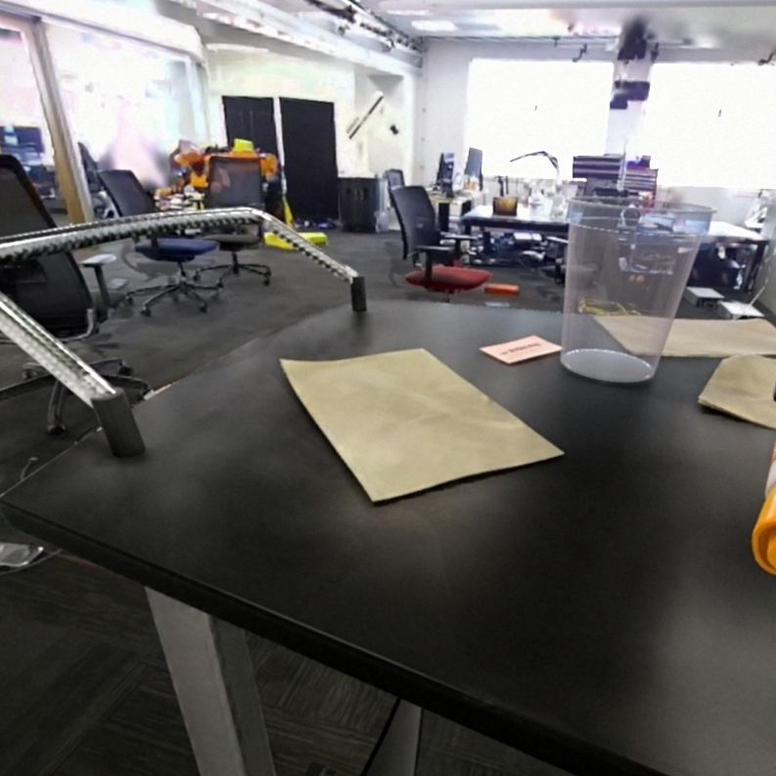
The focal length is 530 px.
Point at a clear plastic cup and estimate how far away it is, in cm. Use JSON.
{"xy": [612, 276], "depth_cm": 32.5}
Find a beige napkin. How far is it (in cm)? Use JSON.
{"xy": [427, 427], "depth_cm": 29.0}
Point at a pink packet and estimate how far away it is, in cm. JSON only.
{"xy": [518, 346], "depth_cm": 41.5}
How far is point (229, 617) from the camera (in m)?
0.183
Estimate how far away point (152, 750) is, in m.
1.098
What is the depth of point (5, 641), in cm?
131.5
